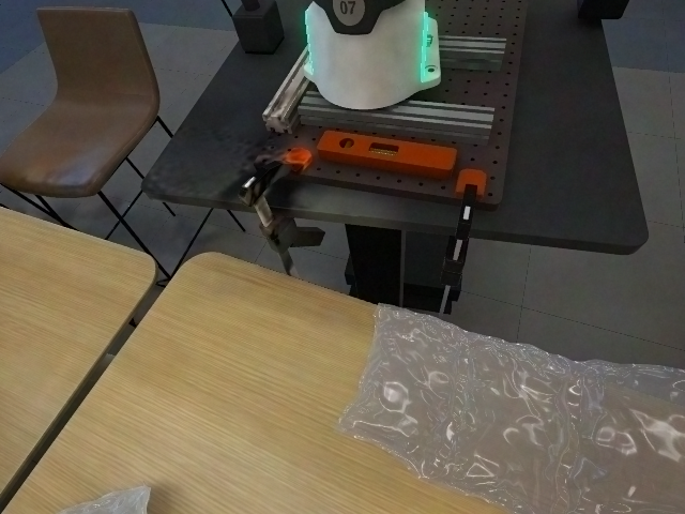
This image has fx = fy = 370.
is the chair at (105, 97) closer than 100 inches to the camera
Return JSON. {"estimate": true}
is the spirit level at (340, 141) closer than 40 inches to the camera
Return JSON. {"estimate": true}
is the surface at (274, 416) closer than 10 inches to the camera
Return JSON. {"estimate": false}
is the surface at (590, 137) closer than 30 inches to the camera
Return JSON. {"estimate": true}
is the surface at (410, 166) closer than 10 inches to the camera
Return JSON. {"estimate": false}
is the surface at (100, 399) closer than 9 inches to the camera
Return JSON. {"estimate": false}
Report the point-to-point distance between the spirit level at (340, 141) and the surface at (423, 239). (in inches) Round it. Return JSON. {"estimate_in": 43}
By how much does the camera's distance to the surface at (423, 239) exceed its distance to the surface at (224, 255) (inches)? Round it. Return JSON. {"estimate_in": 36}
